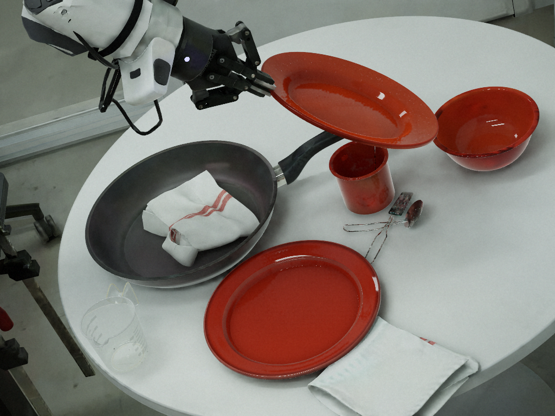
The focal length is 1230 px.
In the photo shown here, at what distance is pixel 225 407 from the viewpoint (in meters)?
1.67

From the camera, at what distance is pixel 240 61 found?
159.7 cm

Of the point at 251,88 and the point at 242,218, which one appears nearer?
the point at 251,88

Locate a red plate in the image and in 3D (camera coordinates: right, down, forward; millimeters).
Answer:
(308,95), at (43, -157, 1709)

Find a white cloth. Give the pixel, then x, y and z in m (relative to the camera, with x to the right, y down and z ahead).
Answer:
(385, 362), at (0.142, 0.204, 1.620)

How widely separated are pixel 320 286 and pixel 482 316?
24.5cm

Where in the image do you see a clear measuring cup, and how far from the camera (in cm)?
[120,334], 170.3 cm

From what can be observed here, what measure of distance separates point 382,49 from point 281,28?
1.21 meters

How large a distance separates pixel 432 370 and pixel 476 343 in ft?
0.27

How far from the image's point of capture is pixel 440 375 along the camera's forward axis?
1.57 meters

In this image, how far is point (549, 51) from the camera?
204.6 cm

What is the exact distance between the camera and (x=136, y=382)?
1743 mm

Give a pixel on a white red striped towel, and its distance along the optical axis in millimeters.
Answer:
[181, 218], 1934 millimeters

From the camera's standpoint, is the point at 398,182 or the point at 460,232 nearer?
the point at 460,232

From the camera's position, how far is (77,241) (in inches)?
79.16

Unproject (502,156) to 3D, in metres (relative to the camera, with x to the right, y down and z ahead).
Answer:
(0.332, -0.076, 1.819)

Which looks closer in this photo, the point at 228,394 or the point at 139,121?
the point at 228,394

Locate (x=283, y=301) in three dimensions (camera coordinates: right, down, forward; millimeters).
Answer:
(8, 135, 1775)

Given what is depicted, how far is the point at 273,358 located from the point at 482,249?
336 mm

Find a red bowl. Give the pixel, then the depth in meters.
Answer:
[482,116], 1.936 meters

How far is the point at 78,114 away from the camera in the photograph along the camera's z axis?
352.1cm

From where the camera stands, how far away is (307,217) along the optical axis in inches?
74.95
